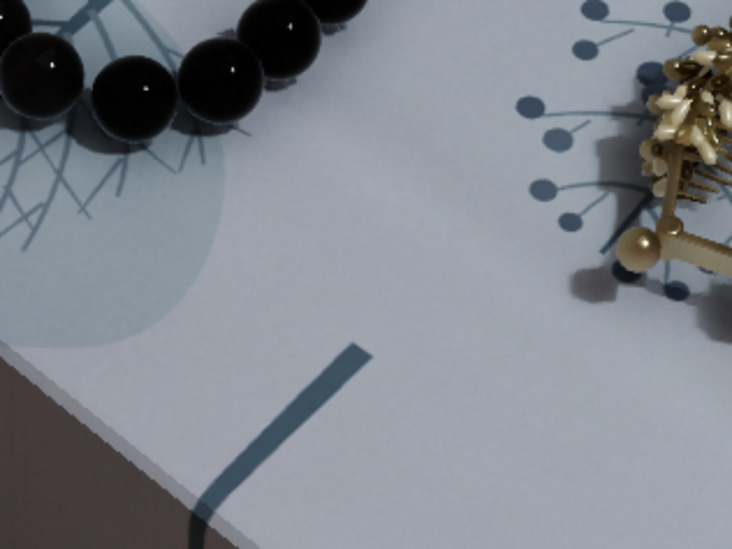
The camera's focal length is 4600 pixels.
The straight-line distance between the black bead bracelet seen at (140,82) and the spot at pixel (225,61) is 0.016 meters.
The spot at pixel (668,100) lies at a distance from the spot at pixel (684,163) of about 0.012 meters.
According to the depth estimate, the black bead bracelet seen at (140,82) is 0.807 meters from the camera.
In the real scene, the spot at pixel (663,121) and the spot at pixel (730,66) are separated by 0.018 meters, point to point.
